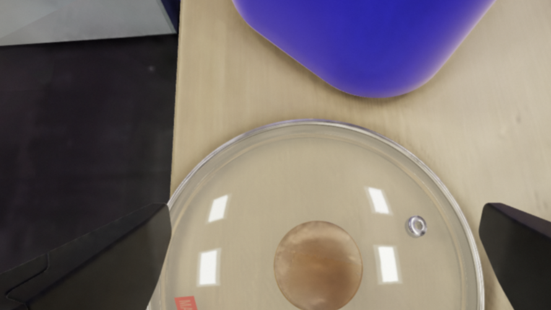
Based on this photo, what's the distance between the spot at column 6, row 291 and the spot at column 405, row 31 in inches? 6.2 inches
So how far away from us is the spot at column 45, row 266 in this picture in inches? 2.8 inches
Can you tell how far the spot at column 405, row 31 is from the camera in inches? 6.4 inches
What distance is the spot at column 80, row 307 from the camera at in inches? 2.8 inches
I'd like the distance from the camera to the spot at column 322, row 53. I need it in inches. 8.2 inches
